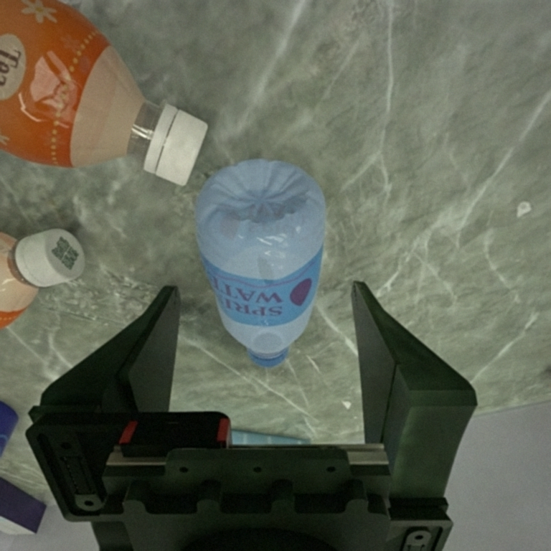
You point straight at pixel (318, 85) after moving 1.0 inches right and 4.0 inches up.
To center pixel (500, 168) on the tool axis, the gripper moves 5.2 inches right and 2.4 inches up.
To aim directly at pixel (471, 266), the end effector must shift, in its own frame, down.
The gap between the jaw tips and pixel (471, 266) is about 6.2 inches.
